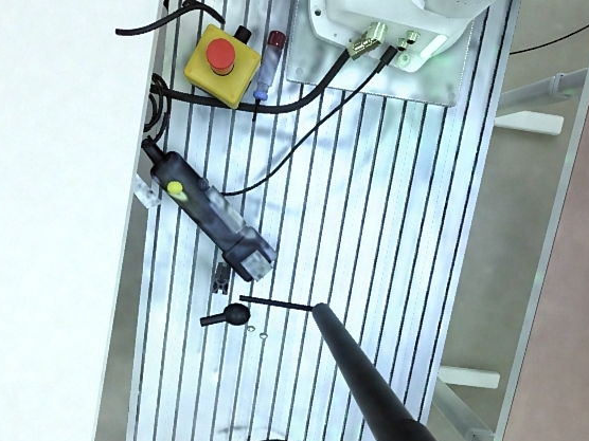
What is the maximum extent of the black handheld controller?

That's around 240 mm.

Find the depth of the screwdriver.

579 mm, roughly.

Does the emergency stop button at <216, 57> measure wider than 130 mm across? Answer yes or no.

no

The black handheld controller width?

The black handheld controller: about 55 mm.

